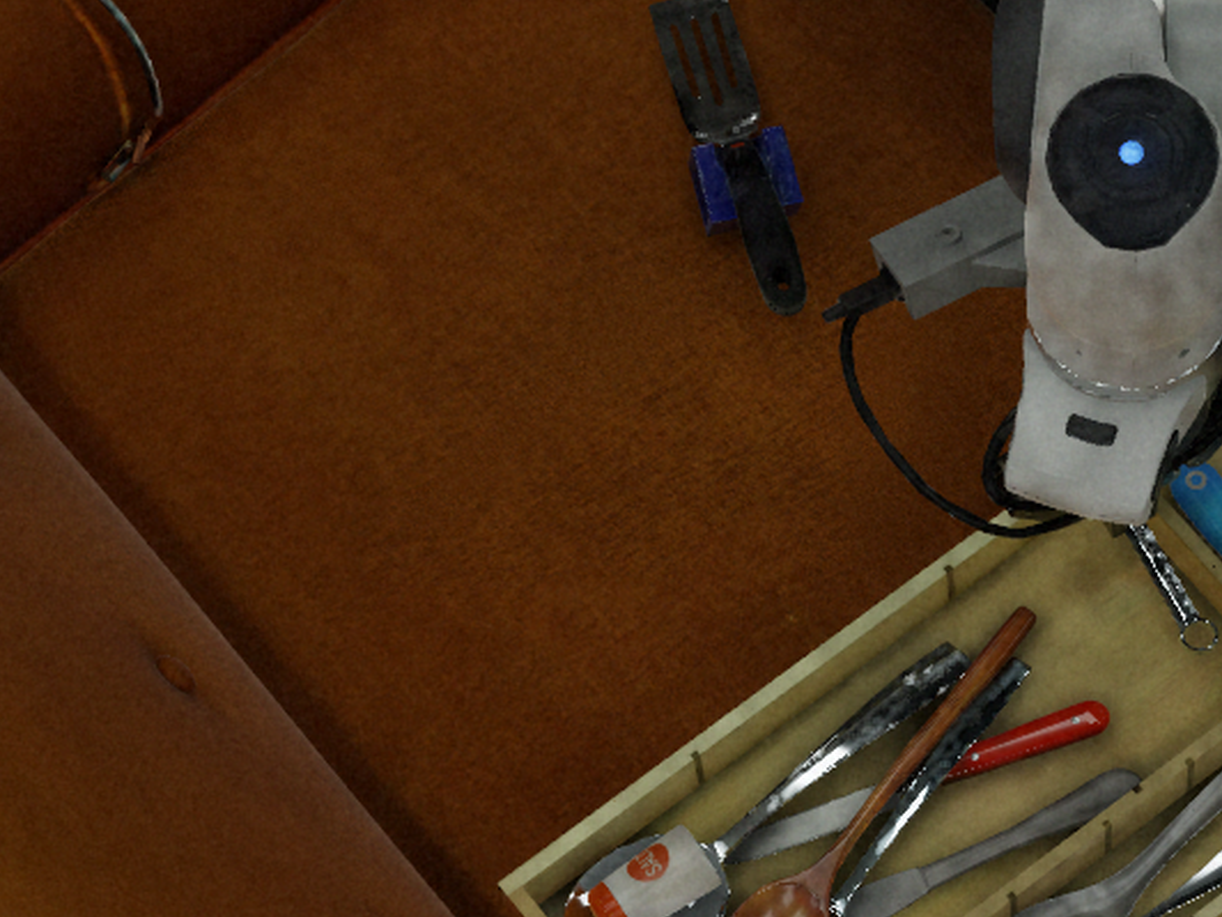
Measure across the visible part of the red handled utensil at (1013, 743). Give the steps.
Actual size: about 7.6 cm
Opposite edges: (955, 763), (1109, 712)
Size in pixels = sqrt((1109 - 955)^2 + (763 - 712)^2) = 162 px
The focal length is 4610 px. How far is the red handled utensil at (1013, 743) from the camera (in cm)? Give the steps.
Distance from the camera = focal length * actual size / size in pixels = 4610 * 7.6 / 162 = 216.3 cm
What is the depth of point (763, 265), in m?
2.340
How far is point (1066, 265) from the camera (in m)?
1.860
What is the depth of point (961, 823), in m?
2.160
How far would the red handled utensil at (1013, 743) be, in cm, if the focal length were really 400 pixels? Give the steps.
Distance from the camera = focal length * actual size / size in pixels = 400 * 7.6 / 162 = 18.8 cm
